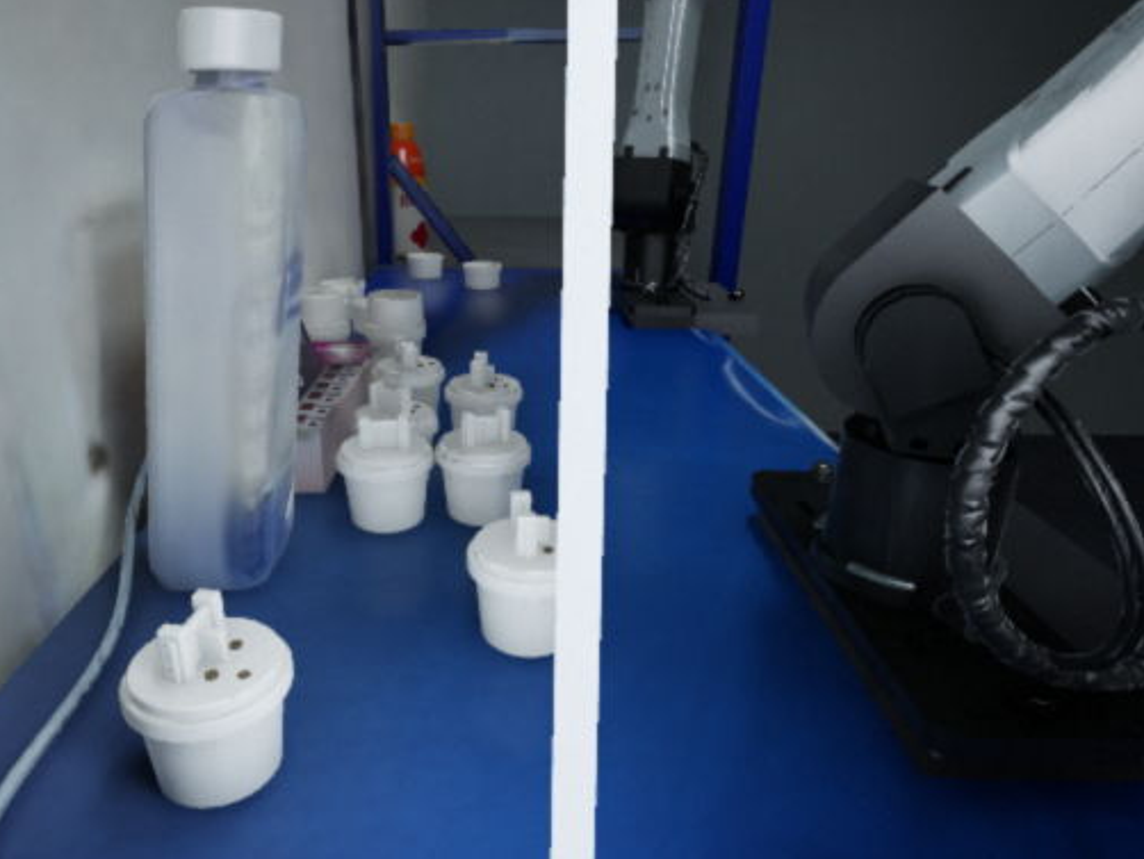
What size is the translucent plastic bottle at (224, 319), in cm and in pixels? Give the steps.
Real size ≈ 21.2 cm
Endpoints: (224, 71), (224, 590)
Size in the image = 590 - 71 = 519 px
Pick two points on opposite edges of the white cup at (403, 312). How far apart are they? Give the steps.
Real size ≈ 4.6 cm
Endpoints: (366, 312), (423, 312)
Size in the image = 423 - 366 = 57 px
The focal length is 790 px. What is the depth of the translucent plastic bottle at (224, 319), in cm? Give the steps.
Depth = focal length × real size / size in the image = 790 × 21.2 / 519 = 32.3 cm
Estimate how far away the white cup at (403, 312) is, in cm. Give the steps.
Depth = focal length × real size / size in the image = 790 × 4.6 / 57 = 63.8 cm
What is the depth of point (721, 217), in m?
1.163
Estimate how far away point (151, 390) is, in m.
0.324
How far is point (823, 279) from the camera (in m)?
0.288
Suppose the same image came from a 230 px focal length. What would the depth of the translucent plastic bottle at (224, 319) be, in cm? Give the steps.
Depth = focal length × real size / size in the image = 230 × 21.2 / 519 = 9.4 cm
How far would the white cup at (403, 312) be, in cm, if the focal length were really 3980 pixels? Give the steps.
Depth = focal length × real size / size in the image = 3980 × 4.6 / 57 = 321.2 cm
